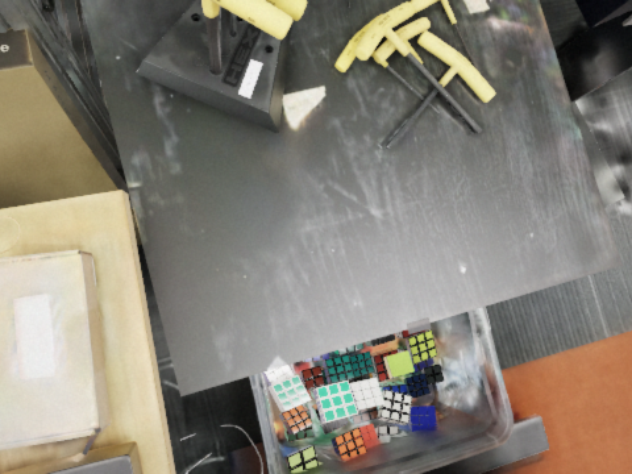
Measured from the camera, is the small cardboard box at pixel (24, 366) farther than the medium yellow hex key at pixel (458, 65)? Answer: Nope
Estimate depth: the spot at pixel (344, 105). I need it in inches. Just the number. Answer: 26.3
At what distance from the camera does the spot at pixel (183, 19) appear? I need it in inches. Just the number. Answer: 24.3
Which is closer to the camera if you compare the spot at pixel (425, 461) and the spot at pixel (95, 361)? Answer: spot at pixel (95, 361)
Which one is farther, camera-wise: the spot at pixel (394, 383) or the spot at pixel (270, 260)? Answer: spot at pixel (394, 383)
